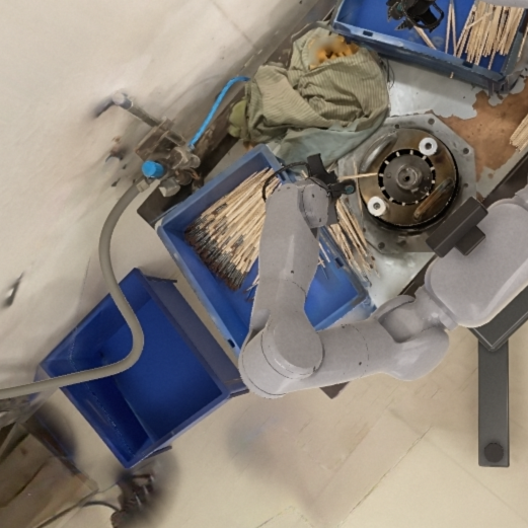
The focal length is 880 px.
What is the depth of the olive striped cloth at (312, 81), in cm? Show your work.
True size ≈ 31.1 cm
Edge pixels: (251, 88), (382, 74)
Apparent size = √((382 - 251)² + (88 - 74)²) = 132 px
Distance = focal length · true size / apparent size = 880 · 31.1 / 132 = 207.3 cm
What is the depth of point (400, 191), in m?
2.01
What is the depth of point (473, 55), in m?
1.98
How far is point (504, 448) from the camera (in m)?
2.57
